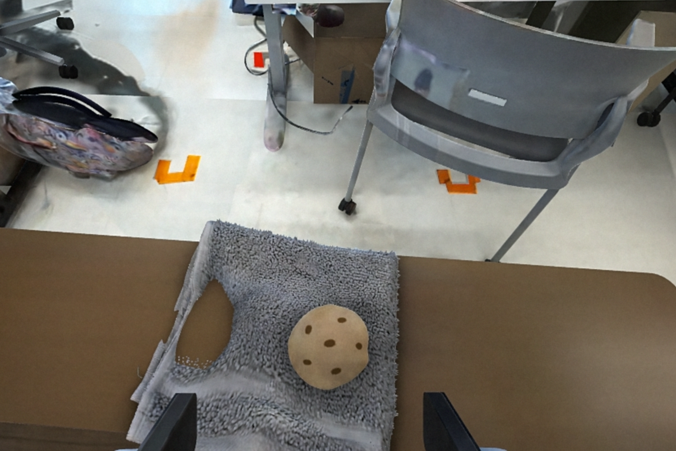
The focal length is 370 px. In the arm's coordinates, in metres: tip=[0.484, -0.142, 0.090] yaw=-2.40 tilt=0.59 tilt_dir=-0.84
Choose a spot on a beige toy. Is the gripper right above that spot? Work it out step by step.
Beige toy: pixel (326, 348)
Spot straight below the gripper: (311, 409)
Offset right in the image ≈ 0.009 m
Offset up in the image ≈ 0.032 m
Image right, in the arm's axes = (cos(yaw), sin(yaw)) = (cos(-2.40), sin(-2.40)) = (-0.737, -0.675)
Image up, in the arm's axes = (-sin(yaw), cos(yaw)) = (0.675, -0.737)
Move = offset right × image right + offset up × image up = 0.009 × (-0.737, -0.675) + 0.032 × (0.675, -0.737) = (0.015, -0.030) m
Target = tip + move = (0.484, -0.142) + (0.015, -0.030) = (0.499, -0.172) m
Distance to move = √(0.015² + (-0.030)²) = 0.034 m
Lined up (within 0.02 m)? 0.034 ≥ 0.02, so no
